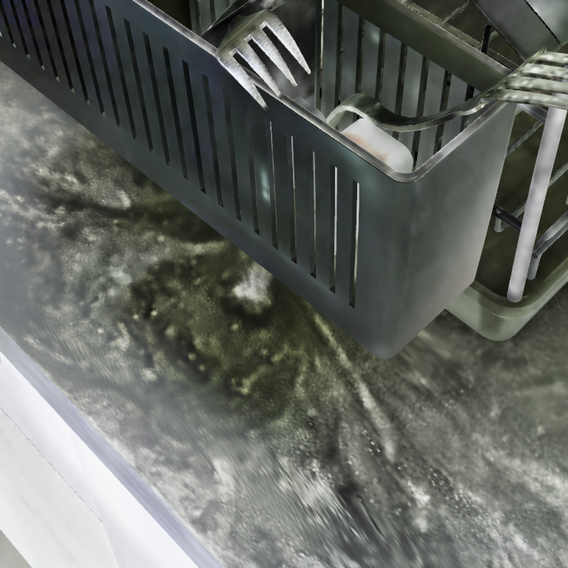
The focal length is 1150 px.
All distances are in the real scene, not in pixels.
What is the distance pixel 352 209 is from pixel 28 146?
0.24 m

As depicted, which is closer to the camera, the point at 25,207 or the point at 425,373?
the point at 425,373

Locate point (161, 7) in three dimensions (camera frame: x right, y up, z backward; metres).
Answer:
(-0.051, 0.116, -0.483)

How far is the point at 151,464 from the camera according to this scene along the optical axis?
47.1 cm

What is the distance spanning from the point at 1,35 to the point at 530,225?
25.8 centimetres

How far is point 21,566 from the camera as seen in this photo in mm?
1353

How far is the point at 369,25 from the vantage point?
16.36 inches

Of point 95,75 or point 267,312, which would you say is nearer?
point 95,75

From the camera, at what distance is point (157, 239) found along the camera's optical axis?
0.54 meters

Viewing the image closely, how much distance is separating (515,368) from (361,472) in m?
0.08

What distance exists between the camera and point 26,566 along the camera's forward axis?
4.439 ft

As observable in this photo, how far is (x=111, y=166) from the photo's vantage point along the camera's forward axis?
56.4 centimetres

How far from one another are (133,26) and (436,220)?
13.0 centimetres

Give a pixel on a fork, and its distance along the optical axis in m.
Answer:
(356, 103), 0.423 m

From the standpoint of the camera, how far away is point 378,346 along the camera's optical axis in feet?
1.43

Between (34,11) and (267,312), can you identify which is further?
(267,312)

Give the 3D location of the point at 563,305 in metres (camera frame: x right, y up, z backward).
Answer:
(0.124, -0.010, -0.512)

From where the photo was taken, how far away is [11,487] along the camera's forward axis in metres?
0.94
